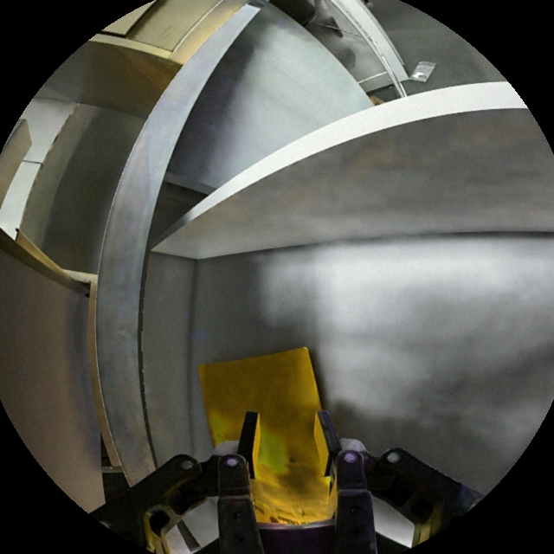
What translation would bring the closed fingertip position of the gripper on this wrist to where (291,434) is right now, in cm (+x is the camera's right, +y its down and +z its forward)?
(0.5, 3.2, 2.2)

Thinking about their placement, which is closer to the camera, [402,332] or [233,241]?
[402,332]

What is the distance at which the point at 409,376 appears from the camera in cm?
9.3

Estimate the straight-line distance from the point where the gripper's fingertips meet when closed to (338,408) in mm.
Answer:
40

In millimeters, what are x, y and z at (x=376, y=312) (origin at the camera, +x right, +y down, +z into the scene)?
(61, 22, 116)

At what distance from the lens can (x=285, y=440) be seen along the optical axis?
0.131 meters

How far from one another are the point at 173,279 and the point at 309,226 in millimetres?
273

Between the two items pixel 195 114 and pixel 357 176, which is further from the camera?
pixel 195 114

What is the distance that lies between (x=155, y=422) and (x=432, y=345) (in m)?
0.427

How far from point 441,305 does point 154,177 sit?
18.6cm

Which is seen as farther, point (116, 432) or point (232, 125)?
point (232, 125)

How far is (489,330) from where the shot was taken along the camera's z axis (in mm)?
64

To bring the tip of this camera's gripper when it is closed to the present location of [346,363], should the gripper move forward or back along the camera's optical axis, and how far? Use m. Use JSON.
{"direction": "forward", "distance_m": 0.019}

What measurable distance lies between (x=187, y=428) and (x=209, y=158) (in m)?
0.452

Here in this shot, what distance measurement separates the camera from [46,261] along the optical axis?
0.105 meters

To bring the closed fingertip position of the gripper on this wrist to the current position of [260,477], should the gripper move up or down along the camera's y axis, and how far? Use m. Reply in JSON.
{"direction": "down", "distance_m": 0.112}

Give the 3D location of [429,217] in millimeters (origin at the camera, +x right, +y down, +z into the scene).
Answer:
(72, -28, 77)

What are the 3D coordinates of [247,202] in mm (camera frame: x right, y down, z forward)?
(-14, -36, 95)

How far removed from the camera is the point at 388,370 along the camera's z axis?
0.104 meters

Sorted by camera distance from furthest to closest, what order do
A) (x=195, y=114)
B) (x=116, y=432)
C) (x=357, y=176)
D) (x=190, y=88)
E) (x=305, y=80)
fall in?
1. (x=305, y=80)
2. (x=195, y=114)
3. (x=190, y=88)
4. (x=116, y=432)
5. (x=357, y=176)

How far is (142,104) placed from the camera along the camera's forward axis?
1.266 feet

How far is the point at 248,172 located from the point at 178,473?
12.7 cm

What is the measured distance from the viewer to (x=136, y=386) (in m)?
0.099

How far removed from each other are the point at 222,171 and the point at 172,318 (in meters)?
0.253

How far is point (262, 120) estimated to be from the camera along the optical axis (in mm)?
189

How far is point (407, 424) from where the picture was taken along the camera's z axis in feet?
0.280

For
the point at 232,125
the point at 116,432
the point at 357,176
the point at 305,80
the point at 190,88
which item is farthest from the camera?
the point at 305,80
